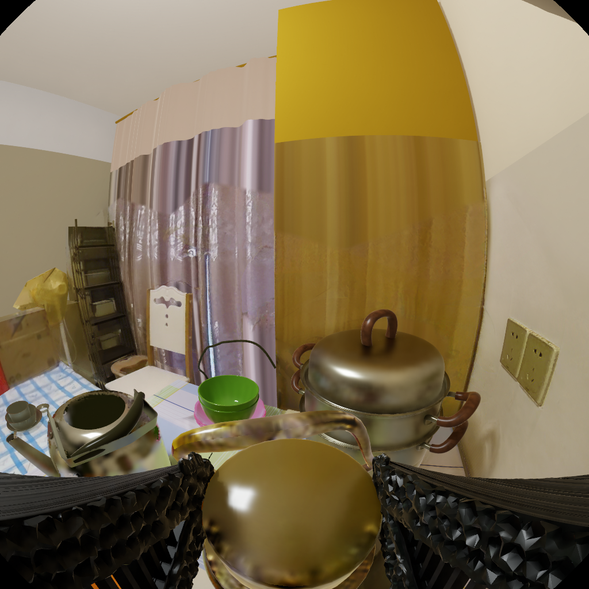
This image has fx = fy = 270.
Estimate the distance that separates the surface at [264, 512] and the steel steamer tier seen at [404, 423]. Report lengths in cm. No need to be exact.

36

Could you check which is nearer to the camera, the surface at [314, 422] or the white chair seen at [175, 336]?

surface at [314, 422]

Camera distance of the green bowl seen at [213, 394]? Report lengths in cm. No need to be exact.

65

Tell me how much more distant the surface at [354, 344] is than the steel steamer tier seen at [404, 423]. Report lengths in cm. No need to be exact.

10

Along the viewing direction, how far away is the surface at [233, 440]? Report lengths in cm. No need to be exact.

11

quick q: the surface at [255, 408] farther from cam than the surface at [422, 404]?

Yes

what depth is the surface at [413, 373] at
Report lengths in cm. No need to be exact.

35

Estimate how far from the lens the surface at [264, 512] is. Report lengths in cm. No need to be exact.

5

